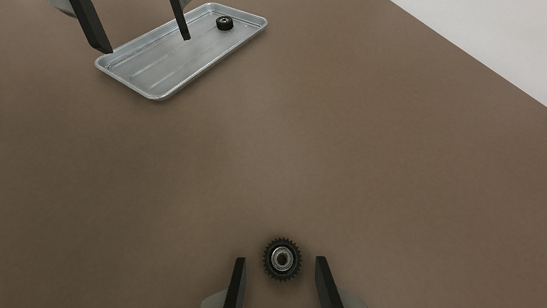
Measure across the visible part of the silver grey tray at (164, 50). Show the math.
Real span ≈ 24.1 cm
Edges: (122, 83), (257, 15)
Apparent span = √((257 − 122)² + (83 − 15)²) = 151 px
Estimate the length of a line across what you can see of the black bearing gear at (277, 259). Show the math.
Real span ≈ 2.7 cm
Edges: (263, 259), (301, 259)
Apparent span = 301 − 263 = 38 px
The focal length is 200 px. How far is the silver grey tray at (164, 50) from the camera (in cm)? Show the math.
Depth = focal length × real span / apparent span = 200 × 24.1 / 151 = 31.9 cm
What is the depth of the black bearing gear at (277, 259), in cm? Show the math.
Depth = focal length × real span / apparent span = 200 × 2.7 / 38 = 14.2 cm
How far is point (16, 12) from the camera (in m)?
0.39
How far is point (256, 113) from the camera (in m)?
0.23
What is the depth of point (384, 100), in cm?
24.5
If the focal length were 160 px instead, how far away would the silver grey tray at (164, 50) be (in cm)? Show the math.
Depth = focal length × real span / apparent span = 160 × 24.1 / 151 = 25.5 cm
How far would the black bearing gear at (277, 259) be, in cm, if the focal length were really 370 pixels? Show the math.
Depth = focal length × real span / apparent span = 370 × 2.7 / 38 = 26.3 cm
